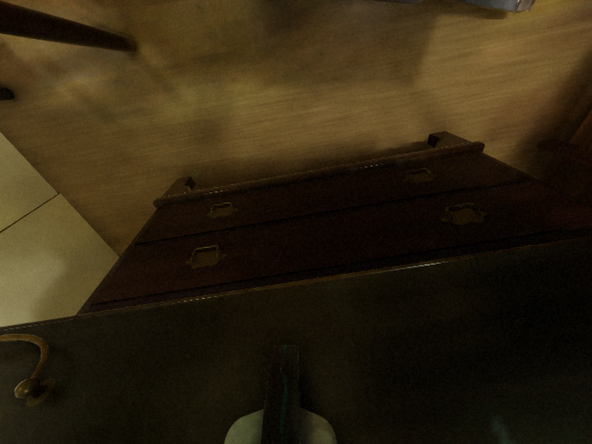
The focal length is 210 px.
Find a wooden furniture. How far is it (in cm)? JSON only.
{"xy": [201, 217], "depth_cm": 57.9}
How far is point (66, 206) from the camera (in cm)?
81.9
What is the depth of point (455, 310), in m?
0.117
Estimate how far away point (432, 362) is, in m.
0.100
